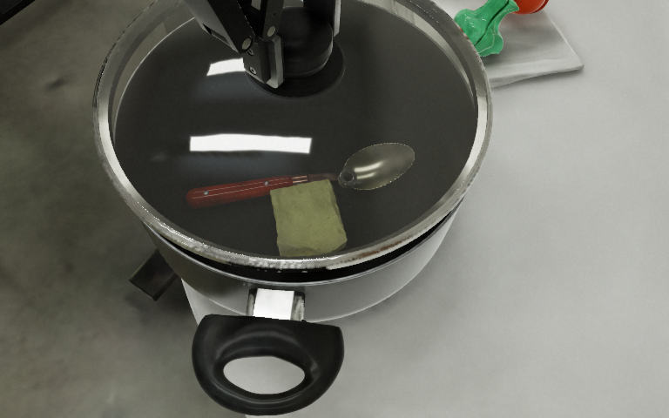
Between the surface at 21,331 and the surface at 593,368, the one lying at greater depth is the surface at 21,331.
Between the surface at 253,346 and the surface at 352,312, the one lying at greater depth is the surface at 352,312.
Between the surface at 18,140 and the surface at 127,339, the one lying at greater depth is the surface at 18,140.
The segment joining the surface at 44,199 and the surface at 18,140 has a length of 19.4 cm.
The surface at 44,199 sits 130.9 cm from the camera.
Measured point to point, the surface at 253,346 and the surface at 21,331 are 105.6 cm apart.
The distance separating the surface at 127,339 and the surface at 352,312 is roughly 90.6 cm.
